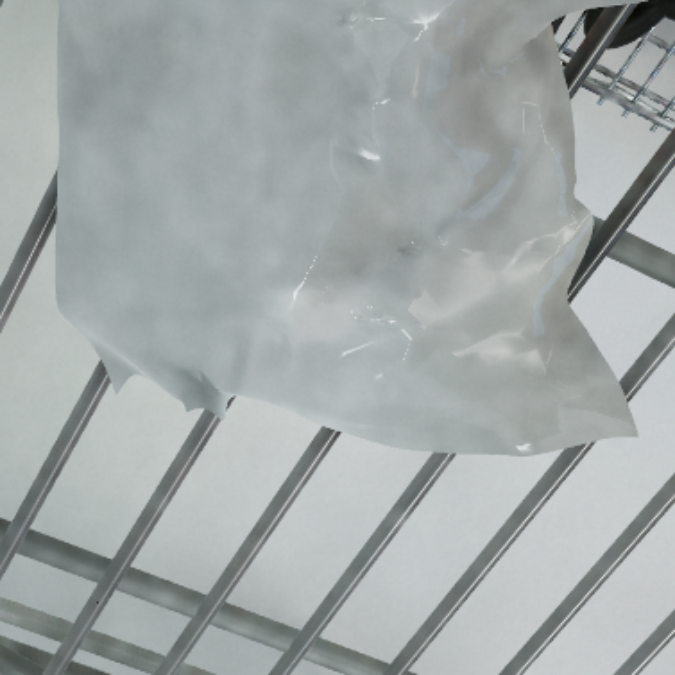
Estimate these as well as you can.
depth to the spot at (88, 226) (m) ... 0.193
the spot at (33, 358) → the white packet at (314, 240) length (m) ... 0.931
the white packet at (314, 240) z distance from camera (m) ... 0.170
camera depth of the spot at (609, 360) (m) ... 1.085
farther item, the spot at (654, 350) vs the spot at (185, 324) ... spot at (654, 350)
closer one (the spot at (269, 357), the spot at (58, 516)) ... spot at (269, 357)
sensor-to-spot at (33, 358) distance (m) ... 1.070
